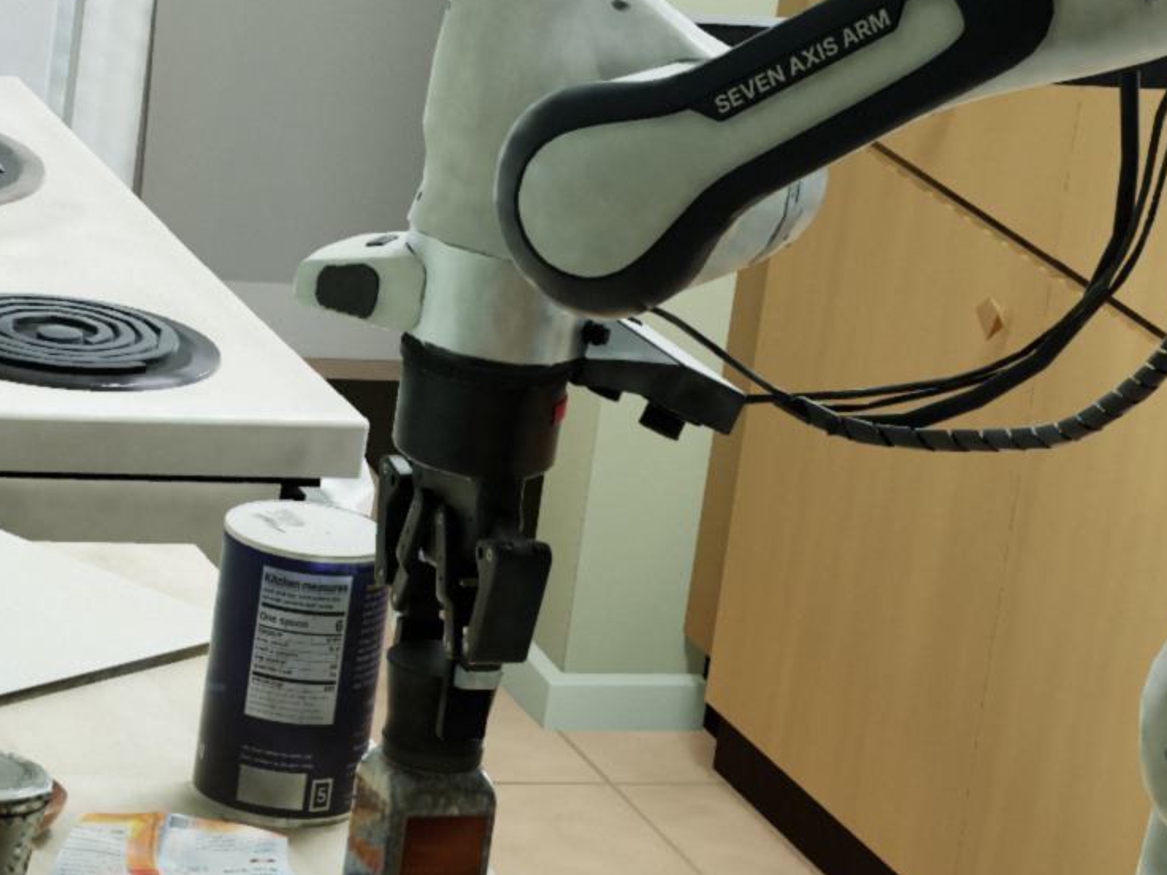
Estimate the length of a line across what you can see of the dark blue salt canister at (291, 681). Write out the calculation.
Real span ≈ 16.2 cm
Edges: (273, 825), (314, 502)
Apparent span = √((314 - 273)² + (825 - 502)²) = 326 px
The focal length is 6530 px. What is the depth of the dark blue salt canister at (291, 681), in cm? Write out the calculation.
Distance from the camera = focal length × real span / apparent span = 6530 × 16.2 / 326 = 324.5 cm
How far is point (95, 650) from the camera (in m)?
3.390
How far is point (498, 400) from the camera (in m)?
2.863
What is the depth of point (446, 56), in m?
2.838
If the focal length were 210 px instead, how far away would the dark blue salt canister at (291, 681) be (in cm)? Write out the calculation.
Distance from the camera = focal length × real span / apparent span = 210 × 16.2 / 326 = 10.4 cm
